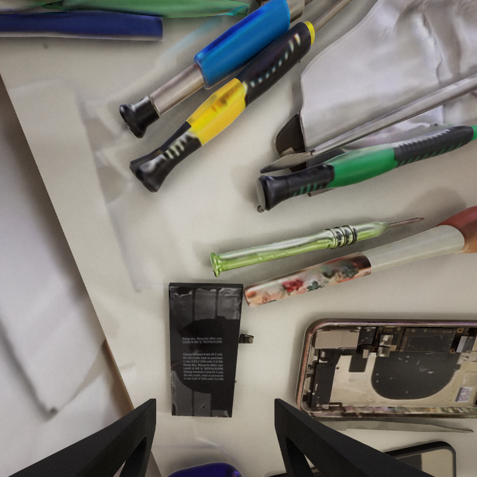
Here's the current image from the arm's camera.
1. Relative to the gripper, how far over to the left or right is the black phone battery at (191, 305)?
14 mm left
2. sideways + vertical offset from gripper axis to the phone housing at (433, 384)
150 mm right, then 10 mm down
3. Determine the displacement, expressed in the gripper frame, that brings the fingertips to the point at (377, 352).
102 mm right, then 16 mm up, then 26 mm forward
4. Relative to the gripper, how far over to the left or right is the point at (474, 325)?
154 mm right
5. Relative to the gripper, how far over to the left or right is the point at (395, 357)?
119 mm right
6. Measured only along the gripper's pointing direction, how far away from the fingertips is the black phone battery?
19 mm
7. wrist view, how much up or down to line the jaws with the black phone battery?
48 mm up
